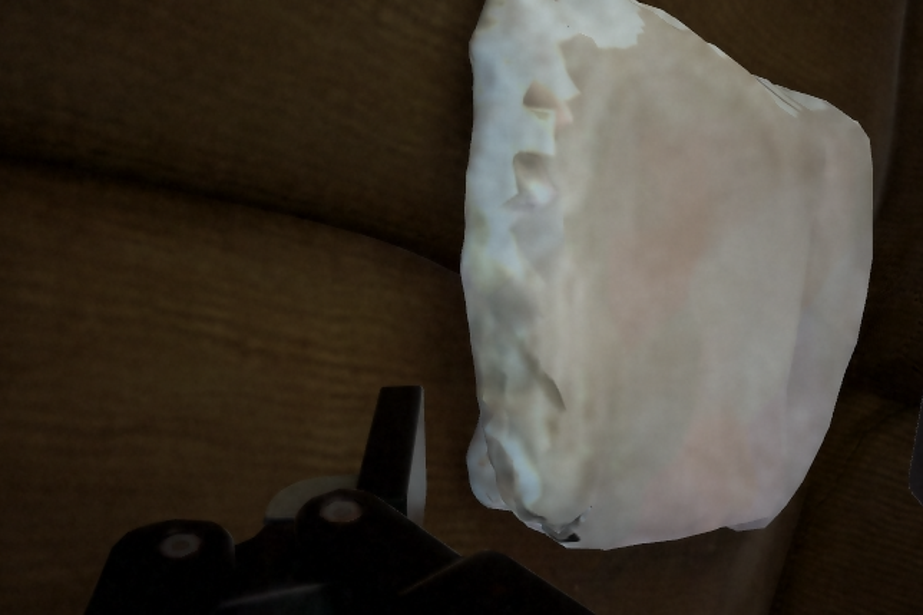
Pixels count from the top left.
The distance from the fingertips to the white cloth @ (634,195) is 50 mm.
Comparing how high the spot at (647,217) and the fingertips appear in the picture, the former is higher.
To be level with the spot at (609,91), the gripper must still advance 38 mm.
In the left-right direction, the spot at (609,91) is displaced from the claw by 6 mm left.
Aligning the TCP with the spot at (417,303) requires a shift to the left.
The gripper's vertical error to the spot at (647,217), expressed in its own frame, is 25 mm up.
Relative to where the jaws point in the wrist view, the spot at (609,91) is 53 mm up.
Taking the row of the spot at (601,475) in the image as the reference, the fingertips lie above it.
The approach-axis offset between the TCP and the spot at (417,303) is 55 mm.
